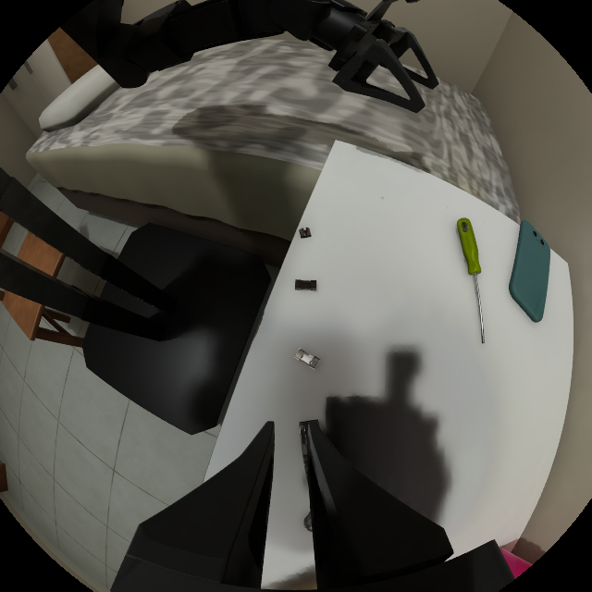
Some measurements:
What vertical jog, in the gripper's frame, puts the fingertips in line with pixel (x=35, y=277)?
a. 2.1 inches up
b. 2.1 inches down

a

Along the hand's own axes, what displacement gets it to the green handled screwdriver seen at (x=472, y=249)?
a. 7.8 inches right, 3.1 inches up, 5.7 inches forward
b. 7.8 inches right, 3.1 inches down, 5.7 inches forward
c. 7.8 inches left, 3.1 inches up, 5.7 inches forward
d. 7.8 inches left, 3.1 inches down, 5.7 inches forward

a

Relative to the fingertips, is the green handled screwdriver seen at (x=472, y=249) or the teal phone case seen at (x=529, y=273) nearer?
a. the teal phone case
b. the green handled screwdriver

b

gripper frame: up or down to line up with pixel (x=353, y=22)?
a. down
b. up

b

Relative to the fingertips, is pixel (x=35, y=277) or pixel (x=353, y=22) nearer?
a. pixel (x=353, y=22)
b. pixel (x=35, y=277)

a

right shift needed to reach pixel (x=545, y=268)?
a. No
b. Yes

b

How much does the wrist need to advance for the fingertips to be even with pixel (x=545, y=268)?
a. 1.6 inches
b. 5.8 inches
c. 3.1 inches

b

